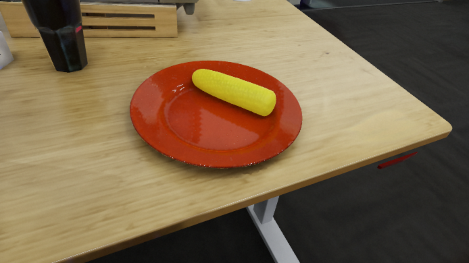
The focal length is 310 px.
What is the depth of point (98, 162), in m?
0.391
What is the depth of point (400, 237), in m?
1.344
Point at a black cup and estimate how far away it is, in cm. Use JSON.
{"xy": [68, 49], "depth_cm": 49.3}
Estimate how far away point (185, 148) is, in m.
0.408
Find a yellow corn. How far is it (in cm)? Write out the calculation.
Position in the image: (207, 77)
Opposite edges: (193, 73), (274, 106)
Apparent span = √((274 − 193)² + (106 − 73)²) = 87 px
Actual span ≈ 14.6 cm
Depth = focal length × actual span ÷ apparent span = 310 × 14.6 ÷ 87 = 52.0 cm
